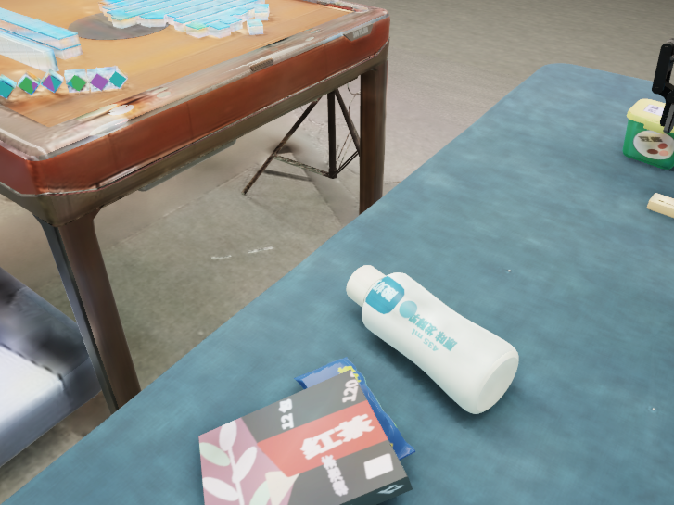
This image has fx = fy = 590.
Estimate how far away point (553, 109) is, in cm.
100.4
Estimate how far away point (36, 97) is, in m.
1.045
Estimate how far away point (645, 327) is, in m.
0.584
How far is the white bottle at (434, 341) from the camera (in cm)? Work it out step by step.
Physical size ≈ 14.5 cm
Edge pixels: (366, 295), (506, 390)
Size in pixels = sqrt((506 - 366)^2 + (390 - 295)^2) = 169 px
Depth = focal length * physical size / size in pixels = 590 * 14.5 / 169 = 50.6 cm
